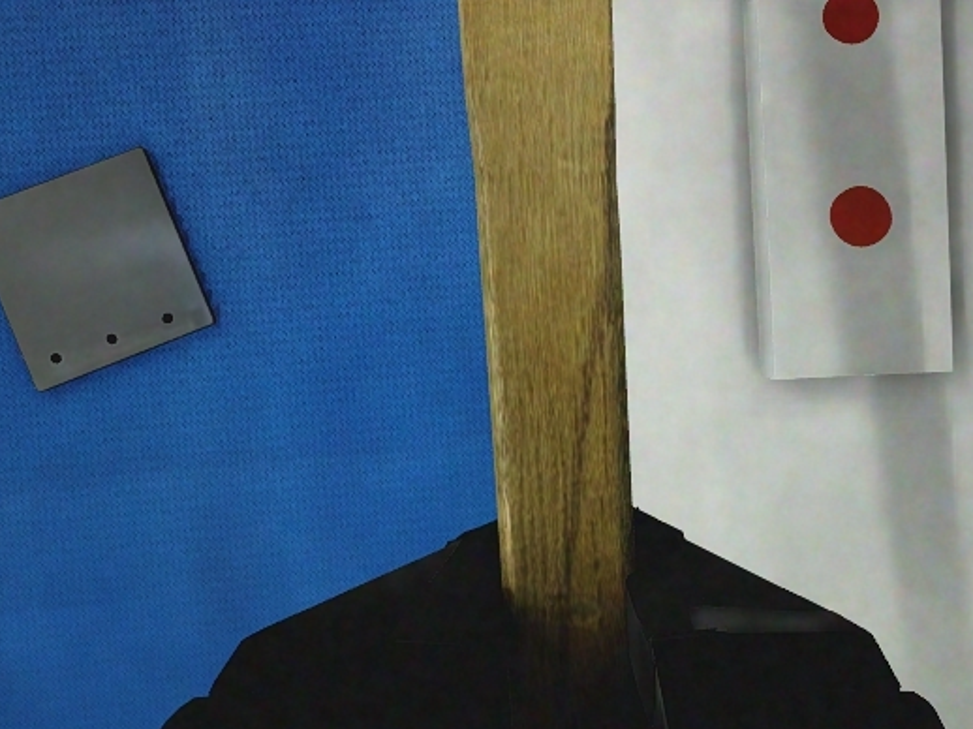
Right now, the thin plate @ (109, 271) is 0.19 meters from the gripper tips.
